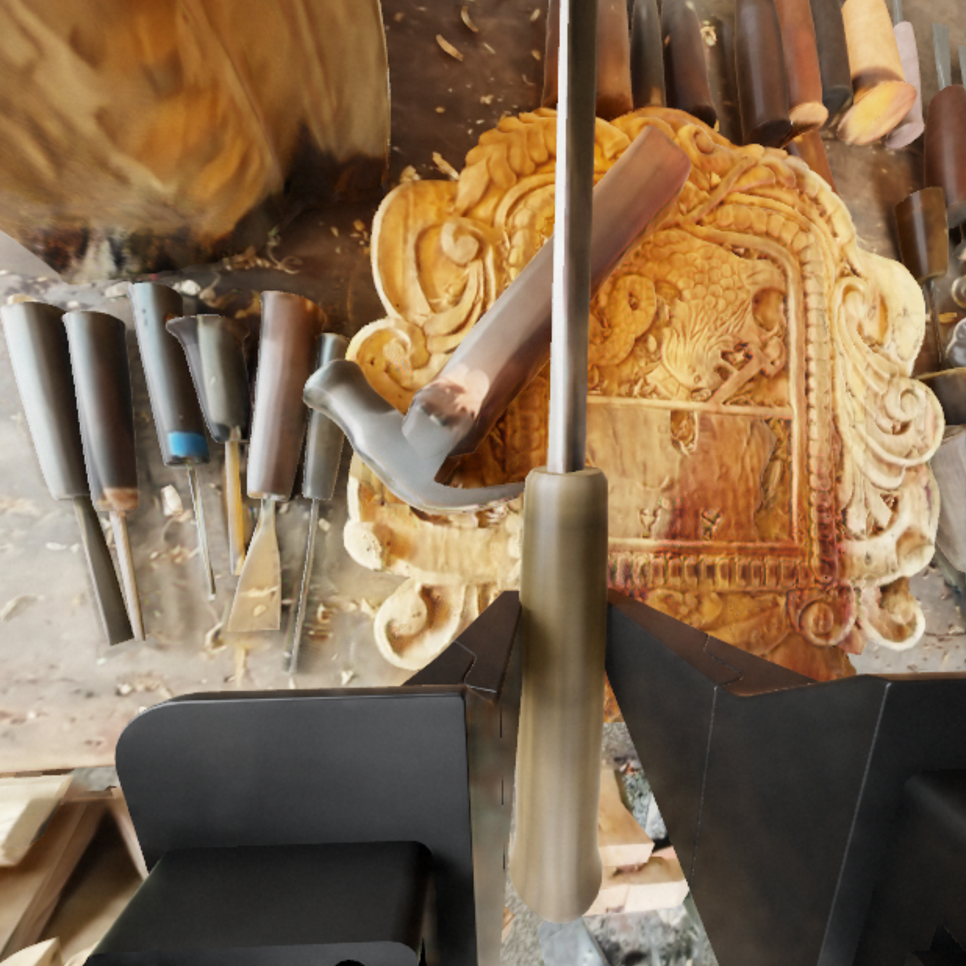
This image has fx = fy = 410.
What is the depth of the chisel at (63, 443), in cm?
24.2
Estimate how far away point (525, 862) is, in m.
0.11
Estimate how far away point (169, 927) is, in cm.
3.1
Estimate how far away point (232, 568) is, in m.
0.27
